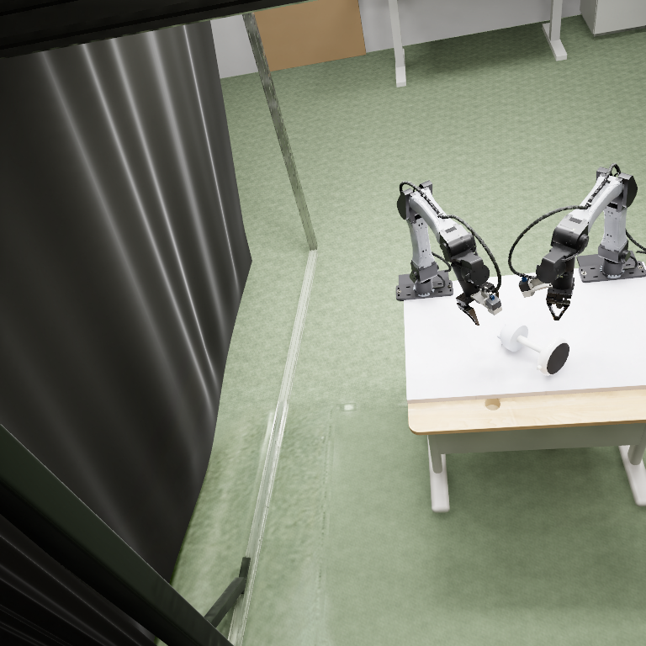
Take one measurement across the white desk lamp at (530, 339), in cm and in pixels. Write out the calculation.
Real span ~ 19.8 cm
Edges: (508, 323), (564, 363)
Apparent span = sqrt((564 - 508)**2 + (363 - 323)**2) = 69 px
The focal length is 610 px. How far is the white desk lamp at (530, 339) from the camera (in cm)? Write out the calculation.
Distance from the camera = focal length * real span / apparent span = 610 * 19.8 / 69 = 175.0 cm
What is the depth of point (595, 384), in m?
1.755
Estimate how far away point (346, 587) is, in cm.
207.6
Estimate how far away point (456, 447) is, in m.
2.109
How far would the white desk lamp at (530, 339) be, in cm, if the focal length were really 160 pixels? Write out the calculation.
Distance from the camera = focal length * real span / apparent span = 160 * 19.8 / 69 = 45.9 cm
